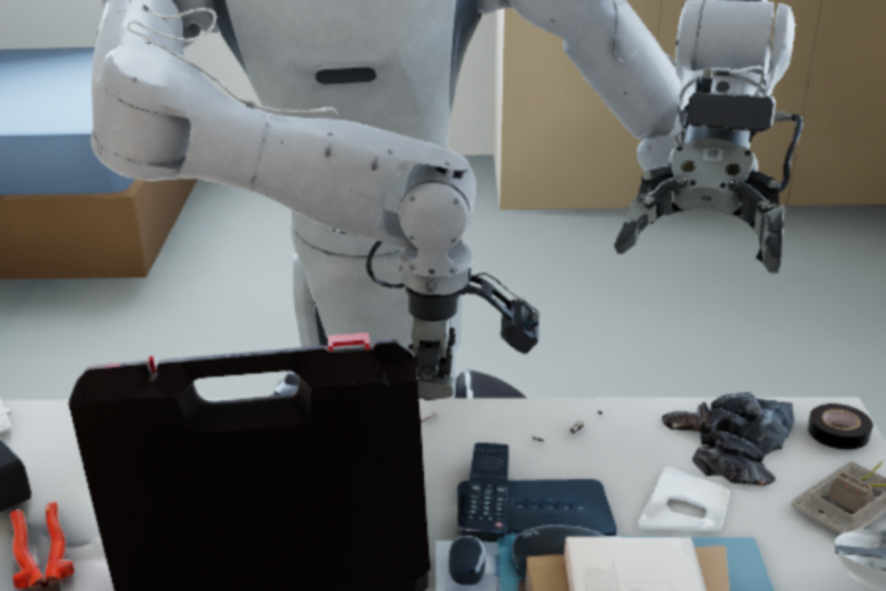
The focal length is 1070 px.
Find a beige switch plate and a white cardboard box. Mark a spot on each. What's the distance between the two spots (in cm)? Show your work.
Beige switch plate: at (858, 495), depth ≈ 116.7 cm
White cardboard box: at (629, 572), depth ≈ 100.7 cm
Gap in the image plane ≈ 29.1 cm
Depth gap = 116.7 - 100.7 = 16.0 cm
Total distance = sqrt(gap in the image plane^2 + depth gap^2) = sqrt(29.1^2 + 16.0^2) = 33.2 cm
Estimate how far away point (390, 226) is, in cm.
114.7
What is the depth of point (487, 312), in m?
3.158
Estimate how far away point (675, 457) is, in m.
1.277
